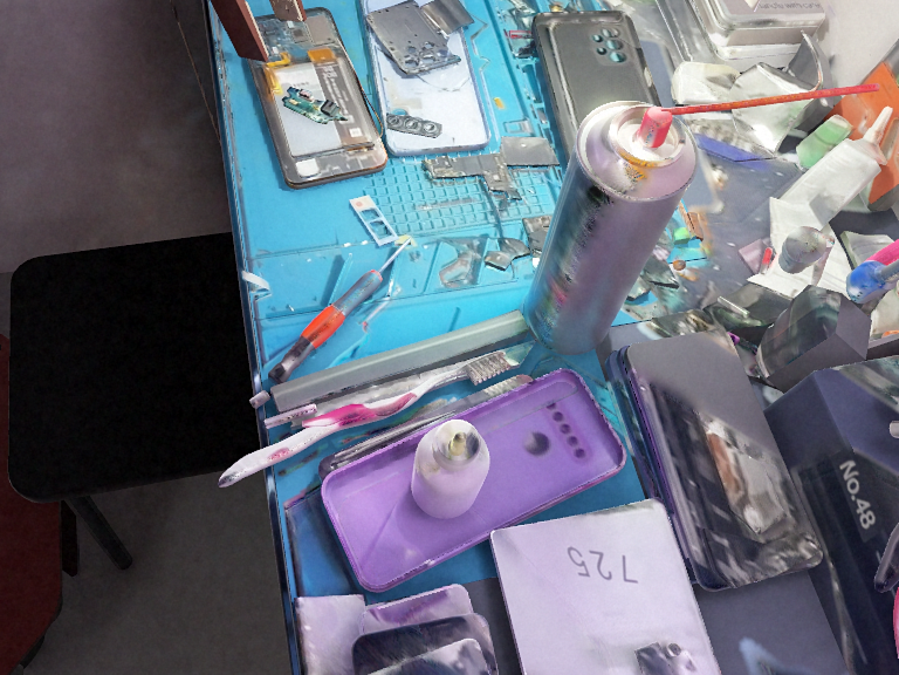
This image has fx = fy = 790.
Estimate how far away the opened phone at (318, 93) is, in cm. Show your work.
Physical size ≈ 7.5 cm
Edges: (262, 111), (359, 81)
Size in the image = sqrt((359 - 262)^2 + (111 - 81)^2) = 102 px
Depth = focal length * physical size / size in the image = 790 * 7.5 / 102 = 58.1 cm
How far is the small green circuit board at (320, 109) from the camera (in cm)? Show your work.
Physical size ≈ 4.2 cm
Edges: (290, 95), (342, 120)
Size in the image = sqrt((342 - 290)^2 + (120 - 95)^2) = 58 px
Depth = focal length * physical size / size in the image = 790 * 4.2 / 58 = 57.2 cm
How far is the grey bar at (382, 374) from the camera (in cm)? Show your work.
Physical size ≈ 16.1 cm
Edges: (277, 410), (527, 326)
Size in the image = sqrt((527 - 277)^2 + (410 - 326)^2) = 264 px
Depth = focal length * physical size / size in the image = 790 * 16.1 / 264 = 48.2 cm
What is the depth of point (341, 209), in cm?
53.7
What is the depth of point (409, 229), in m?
0.54
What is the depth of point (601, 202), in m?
0.36
